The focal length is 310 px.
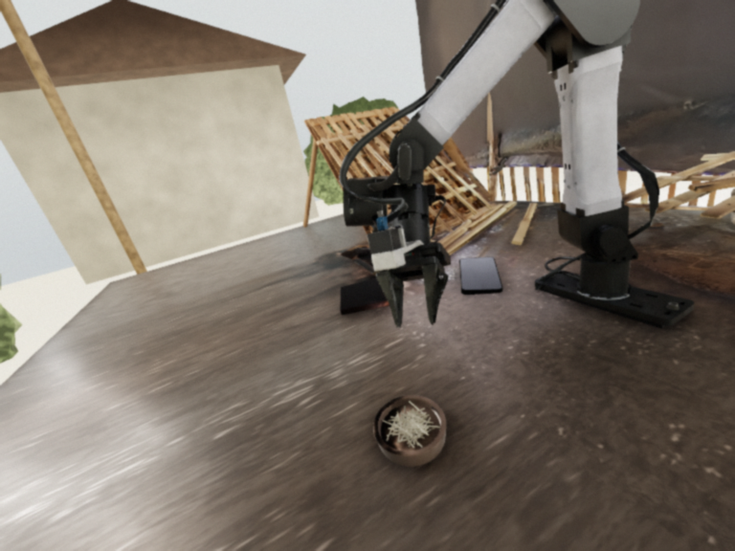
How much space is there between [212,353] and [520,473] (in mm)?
540

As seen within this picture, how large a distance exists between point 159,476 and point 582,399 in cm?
48.6

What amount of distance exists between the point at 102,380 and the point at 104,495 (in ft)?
1.052

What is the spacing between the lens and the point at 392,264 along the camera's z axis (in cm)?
35.1

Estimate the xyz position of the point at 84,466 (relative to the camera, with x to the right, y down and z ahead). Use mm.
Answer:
(-362, 244, 397)

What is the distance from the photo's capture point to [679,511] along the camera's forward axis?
0.234m

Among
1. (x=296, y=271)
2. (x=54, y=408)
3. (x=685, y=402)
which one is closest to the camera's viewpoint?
(x=685, y=402)

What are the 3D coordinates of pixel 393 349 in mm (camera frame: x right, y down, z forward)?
(42, 118, 492)

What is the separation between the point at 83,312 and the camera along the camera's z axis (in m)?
1.040

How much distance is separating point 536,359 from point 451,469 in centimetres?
19.8

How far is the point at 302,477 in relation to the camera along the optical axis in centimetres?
32.1

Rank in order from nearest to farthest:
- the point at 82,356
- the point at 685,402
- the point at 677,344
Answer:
the point at 685,402 → the point at 677,344 → the point at 82,356

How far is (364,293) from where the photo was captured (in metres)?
0.681

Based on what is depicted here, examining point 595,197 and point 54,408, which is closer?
point 595,197

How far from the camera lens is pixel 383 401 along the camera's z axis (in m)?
0.396

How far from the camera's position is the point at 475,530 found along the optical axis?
24.9 cm

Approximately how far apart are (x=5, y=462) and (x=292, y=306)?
480 mm

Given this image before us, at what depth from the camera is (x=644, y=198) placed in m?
1.496

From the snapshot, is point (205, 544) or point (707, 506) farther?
point (205, 544)

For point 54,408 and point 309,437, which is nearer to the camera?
point 309,437

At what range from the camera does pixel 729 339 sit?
37.9 centimetres

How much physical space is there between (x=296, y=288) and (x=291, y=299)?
0.231ft

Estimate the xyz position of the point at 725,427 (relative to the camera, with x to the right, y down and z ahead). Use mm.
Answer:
(328, 139, 284)
